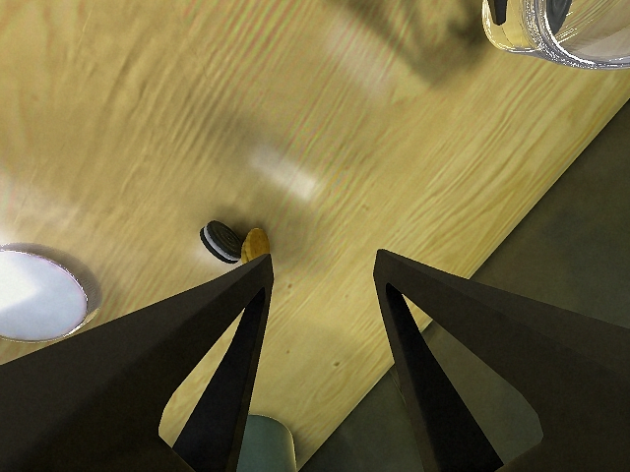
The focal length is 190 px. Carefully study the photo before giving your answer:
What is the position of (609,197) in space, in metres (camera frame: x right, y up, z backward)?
(0.306, 0.040, -0.200)

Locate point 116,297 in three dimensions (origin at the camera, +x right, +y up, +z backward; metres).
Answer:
(-0.187, -0.058, -0.181)

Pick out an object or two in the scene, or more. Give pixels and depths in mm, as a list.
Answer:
- black sandwich biscuit [227, 247]: 151 mm

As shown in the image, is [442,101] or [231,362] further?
[442,101]

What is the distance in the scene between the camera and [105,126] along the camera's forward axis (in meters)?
0.14

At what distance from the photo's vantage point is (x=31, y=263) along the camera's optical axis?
14.9 centimetres

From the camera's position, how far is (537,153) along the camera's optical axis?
228mm

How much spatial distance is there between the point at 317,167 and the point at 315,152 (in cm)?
1.3

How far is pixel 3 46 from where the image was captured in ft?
0.41

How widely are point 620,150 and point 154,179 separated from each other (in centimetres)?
47.7

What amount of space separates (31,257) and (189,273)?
10.6cm

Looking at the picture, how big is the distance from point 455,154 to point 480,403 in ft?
0.81

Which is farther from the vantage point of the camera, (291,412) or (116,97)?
(291,412)

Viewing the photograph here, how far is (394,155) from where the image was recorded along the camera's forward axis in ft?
0.64

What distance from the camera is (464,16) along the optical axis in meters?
0.17

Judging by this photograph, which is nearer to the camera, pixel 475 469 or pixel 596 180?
pixel 475 469

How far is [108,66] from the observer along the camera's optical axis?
0.444 feet

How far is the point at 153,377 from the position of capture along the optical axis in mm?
26
